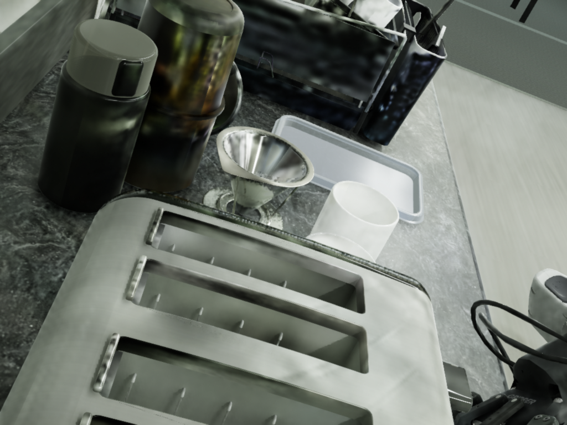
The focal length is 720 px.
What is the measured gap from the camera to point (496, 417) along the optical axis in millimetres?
535

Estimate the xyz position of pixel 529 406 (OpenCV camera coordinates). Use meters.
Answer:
(0.185, 0.146, 0.543)

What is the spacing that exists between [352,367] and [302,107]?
0.70 m

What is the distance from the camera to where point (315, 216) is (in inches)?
34.63

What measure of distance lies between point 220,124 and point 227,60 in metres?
0.19

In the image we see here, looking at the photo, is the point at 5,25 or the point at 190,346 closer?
the point at 190,346

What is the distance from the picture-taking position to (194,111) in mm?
746

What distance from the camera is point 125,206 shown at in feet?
1.50

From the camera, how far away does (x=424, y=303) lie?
0.48 meters

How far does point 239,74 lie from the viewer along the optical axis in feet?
2.99

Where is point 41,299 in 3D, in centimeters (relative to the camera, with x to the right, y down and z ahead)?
(-20.6, 7.4, 61.4)

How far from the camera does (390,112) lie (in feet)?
3.46

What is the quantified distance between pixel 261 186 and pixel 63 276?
222 mm

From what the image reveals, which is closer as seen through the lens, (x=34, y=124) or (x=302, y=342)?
(x=302, y=342)

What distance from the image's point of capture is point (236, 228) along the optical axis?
46.8 centimetres

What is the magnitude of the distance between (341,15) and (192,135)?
358 mm

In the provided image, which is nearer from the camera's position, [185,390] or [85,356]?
[85,356]
